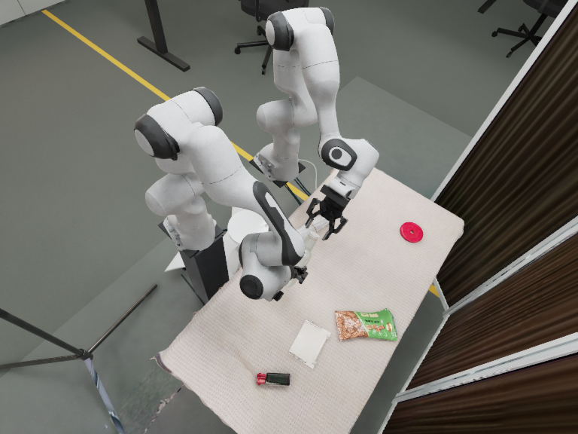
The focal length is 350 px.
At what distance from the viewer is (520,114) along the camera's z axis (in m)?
1.365

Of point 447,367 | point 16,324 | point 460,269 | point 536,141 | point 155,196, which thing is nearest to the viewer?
point 155,196

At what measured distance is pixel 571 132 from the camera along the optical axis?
117.9cm

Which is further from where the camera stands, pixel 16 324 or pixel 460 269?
pixel 460 269

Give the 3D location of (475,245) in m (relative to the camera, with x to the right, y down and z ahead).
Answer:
(0.903, 0.137, 1.707)

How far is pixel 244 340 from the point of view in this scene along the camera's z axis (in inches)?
47.80

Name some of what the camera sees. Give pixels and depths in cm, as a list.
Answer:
- red round disc [408, 226]: 151.3 cm
- white plastic tray [308, 351]: 121.0 cm
- light stand [25, 325]: 117.3 cm
- black bottle [269, 381]: 112.1 cm

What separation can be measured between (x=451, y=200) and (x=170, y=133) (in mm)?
1550

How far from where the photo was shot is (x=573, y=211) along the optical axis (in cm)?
120.6

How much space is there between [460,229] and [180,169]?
1202mm

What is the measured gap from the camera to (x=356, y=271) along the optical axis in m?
1.389

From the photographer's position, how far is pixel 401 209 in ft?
5.148

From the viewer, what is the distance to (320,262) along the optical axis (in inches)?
55.02

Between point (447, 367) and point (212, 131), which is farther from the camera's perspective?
point (447, 367)

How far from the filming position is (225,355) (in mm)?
1184

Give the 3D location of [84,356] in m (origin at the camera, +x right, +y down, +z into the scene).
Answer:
(-0.910, 0.618, 1.568)

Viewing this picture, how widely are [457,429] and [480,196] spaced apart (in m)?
1.021

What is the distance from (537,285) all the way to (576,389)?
0.562 m
